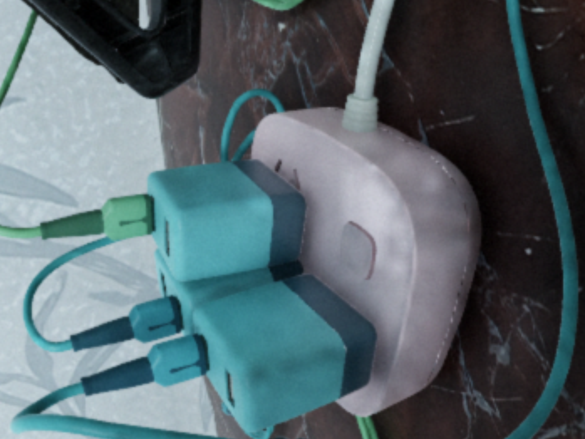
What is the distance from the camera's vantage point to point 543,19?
0.338 ft

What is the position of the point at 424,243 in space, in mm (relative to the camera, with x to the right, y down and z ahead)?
(34, 6, 120)

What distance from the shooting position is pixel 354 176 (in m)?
0.138

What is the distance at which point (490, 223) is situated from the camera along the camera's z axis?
134 mm

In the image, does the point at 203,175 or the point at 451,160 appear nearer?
the point at 451,160

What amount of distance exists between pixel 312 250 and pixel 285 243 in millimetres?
13

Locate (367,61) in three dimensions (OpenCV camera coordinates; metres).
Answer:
(0.023, -0.048, 0.139)

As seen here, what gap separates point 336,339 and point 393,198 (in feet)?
0.141

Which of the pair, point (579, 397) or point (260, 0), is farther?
point (260, 0)

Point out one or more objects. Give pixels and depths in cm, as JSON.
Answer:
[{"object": "smaller teal plug", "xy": [252, 233], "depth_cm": 15.0}, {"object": "larger teal plug", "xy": [294, 335], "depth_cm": 13.3}]

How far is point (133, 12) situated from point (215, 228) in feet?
0.259

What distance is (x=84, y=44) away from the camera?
0.087 m

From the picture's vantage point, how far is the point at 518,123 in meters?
0.118

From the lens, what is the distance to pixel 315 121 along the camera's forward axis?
6.14 inches

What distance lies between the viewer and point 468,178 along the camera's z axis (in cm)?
13.8

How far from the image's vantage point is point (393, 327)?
135mm

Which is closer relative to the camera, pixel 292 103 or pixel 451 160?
pixel 451 160

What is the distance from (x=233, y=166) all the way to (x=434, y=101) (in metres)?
0.075
